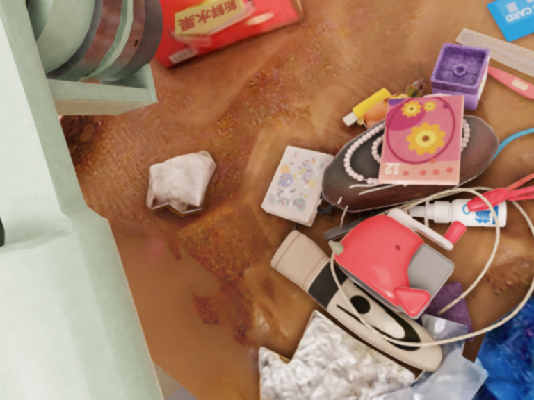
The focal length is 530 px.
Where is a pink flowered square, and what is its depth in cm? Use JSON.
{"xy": [419, 160], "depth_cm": 46.6}
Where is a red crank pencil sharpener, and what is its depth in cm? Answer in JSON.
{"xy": [405, 259], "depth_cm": 44.3}
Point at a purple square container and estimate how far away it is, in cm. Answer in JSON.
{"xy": [453, 73], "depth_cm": 52.4}
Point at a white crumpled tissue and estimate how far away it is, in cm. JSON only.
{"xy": [176, 187], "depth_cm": 60.2}
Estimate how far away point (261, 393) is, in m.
0.498
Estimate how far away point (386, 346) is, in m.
0.461
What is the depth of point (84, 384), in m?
0.169
